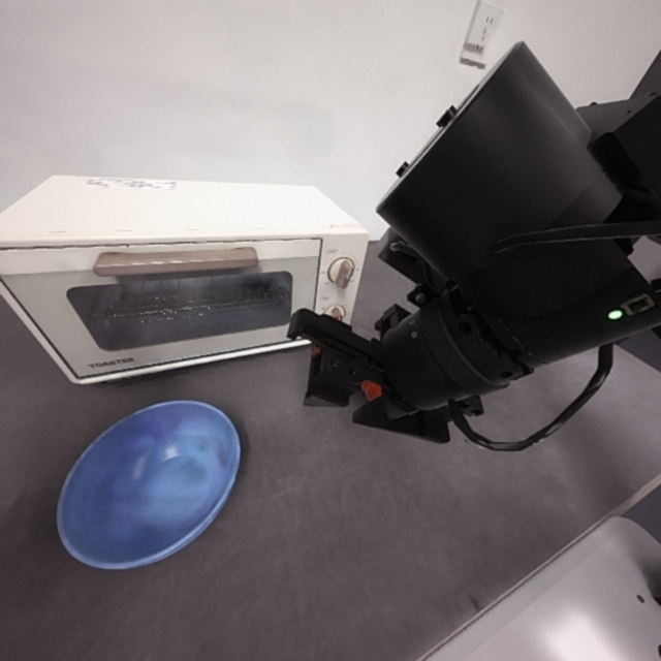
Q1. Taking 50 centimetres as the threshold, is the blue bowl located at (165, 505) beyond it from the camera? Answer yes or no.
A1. No

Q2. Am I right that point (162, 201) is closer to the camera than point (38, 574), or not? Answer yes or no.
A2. No

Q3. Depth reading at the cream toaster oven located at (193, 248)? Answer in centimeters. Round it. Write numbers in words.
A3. Twenty-six centimetres

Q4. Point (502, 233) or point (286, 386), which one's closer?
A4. Point (502, 233)

